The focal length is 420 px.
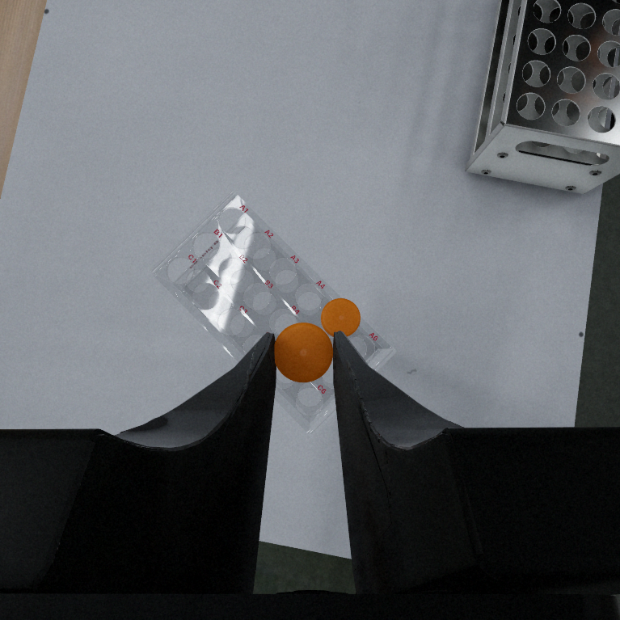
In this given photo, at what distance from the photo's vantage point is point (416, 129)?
360 mm

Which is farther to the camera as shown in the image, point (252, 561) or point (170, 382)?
point (170, 382)

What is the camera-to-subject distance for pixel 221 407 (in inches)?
3.37

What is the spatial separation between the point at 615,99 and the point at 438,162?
123 mm

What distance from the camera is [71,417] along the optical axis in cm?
34.0

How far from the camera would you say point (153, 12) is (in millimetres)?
368

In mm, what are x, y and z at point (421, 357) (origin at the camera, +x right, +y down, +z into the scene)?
(91, 39, 342)

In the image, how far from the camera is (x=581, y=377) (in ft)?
3.262

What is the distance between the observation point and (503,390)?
33.9 cm

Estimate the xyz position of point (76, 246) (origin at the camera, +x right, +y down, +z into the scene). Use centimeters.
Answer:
(-19.4, -5.2, 35.2)

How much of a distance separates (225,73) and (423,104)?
0.172 metres

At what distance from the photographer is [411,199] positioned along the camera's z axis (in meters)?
0.355

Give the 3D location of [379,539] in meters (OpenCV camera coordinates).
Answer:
(0.011, 0.037, 0.067)

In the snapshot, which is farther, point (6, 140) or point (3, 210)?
point (6, 140)

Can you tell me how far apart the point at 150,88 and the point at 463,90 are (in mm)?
269

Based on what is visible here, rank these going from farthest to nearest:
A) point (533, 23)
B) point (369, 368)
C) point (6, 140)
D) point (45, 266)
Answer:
point (6, 140)
point (45, 266)
point (533, 23)
point (369, 368)

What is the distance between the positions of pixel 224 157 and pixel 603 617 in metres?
0.375

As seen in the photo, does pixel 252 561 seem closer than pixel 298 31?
Yes

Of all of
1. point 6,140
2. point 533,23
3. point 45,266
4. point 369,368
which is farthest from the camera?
point 6,140

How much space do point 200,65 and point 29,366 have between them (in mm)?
291

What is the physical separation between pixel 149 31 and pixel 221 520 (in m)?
0.422

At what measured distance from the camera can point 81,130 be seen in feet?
1.180

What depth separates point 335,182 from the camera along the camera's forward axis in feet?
1.169
